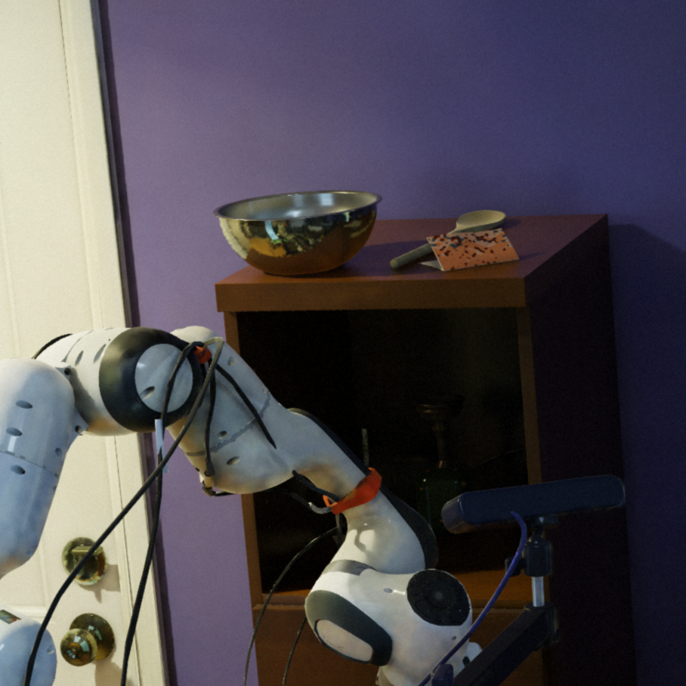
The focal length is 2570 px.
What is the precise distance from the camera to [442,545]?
124.67 inches

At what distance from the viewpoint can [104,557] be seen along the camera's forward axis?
354.7 centimetres

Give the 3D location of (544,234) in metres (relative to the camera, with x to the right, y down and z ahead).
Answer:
(0.242, -0.130, 3.083)

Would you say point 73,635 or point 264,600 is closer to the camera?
point 264,600

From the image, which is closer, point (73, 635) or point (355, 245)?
point (355, 245)

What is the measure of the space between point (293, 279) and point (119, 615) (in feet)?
2.694

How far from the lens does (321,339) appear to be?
127.33 inches

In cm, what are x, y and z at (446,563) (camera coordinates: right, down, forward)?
(12.4, 26.6, 309.1)

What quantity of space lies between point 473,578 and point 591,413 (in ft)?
0.833

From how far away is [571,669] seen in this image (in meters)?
3.003

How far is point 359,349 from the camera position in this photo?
3.329 meters

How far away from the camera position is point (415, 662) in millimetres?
2735

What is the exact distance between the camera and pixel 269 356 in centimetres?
306.2

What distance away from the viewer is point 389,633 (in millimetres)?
2731

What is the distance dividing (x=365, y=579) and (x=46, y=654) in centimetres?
45.4

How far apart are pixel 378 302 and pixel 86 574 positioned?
0.858m
